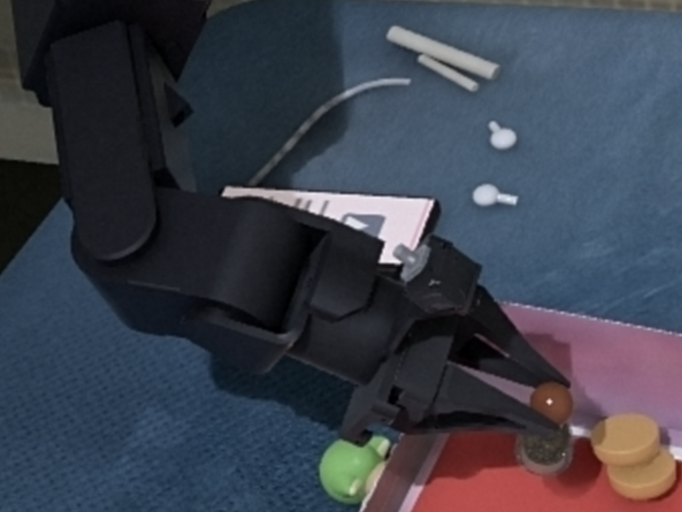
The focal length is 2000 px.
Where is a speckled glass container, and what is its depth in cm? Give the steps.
Pixel: (541, 456)
Edge pixels: (517, 459), (572, 445)
Size in pixels = √((572 - 517)² + (459 - 445)²) = 57 px
Physical size ≈ 3.1 cm
Depth = focal length · physical size / size in pixels = 2000 · 3.1 / 57 = 108.8 cm
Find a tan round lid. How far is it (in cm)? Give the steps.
Pixel: (632, 430)
Edge pixels: (591, 440), (659, 440)
Size in pixels = 659 - 591 = 68 px
Physical size ≈ 3.8 cm
Depth = focal length · physical size / size in pixels = 2000 · 3.8 / 68 = 111.8 cm
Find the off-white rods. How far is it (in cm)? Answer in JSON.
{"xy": [428, 51], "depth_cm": 148.5}
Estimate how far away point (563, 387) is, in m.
1.040
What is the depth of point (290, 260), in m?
1.004
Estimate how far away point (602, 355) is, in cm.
114.7
